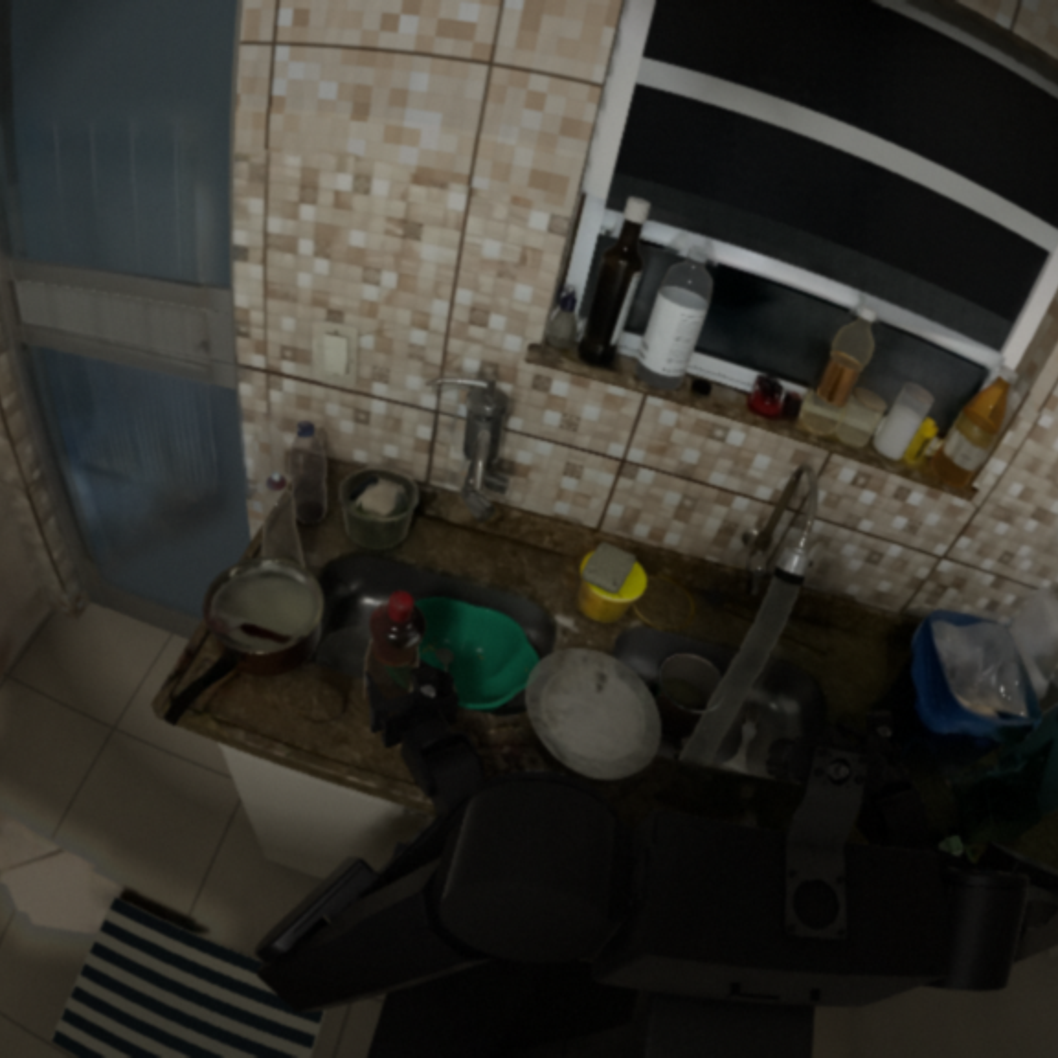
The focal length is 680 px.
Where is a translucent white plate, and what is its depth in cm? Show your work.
Location: (581, 720)
Opposite edges: (541, 661), (646, 765)
Size in pixels = √((646 - 541)² + (765 - 661)²) = 148 px
Real size ≈ 22.5 cm
Distance = focal length × real size / size in pixels = 680 × 22.5 / 148 = 103.4 cm
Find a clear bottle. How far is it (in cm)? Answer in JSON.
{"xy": [303, 489], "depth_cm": 113.4}
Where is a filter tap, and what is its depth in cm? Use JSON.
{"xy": [485, 414], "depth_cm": 102.5}
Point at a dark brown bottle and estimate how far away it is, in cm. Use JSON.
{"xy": [592, 344], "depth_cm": 99.5}
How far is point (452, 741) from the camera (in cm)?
79.9
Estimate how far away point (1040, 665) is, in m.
1.005
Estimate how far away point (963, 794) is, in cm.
95.9
